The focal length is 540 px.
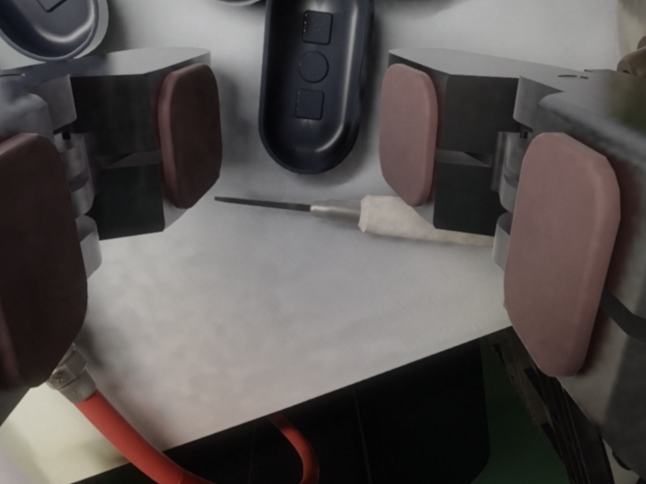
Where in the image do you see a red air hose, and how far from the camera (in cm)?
(152, 463), 19.5 cm

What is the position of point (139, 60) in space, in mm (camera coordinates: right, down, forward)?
(-40, -40, 118)

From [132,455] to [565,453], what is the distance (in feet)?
1.814

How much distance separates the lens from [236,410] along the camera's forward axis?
202mm

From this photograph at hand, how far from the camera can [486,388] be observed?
1.135 metres

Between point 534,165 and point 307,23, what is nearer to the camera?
point 534,165

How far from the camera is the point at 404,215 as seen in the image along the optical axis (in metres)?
0.162

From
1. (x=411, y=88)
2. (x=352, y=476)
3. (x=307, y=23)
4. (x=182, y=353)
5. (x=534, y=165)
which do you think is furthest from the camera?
(x=352, y=476)

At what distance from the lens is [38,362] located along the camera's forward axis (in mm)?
68

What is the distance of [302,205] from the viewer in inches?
6.47

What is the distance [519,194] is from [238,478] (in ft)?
2.878

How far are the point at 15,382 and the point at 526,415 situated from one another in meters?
1.250

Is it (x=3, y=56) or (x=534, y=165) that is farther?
(x=3, y=56)

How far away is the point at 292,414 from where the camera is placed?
73.1cm

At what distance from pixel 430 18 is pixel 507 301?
0.100 m

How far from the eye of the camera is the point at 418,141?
0.378 feet

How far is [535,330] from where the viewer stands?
7.4 cm

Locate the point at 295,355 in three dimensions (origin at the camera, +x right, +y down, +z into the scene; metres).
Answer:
(-0.010, 0.040, 0.194)
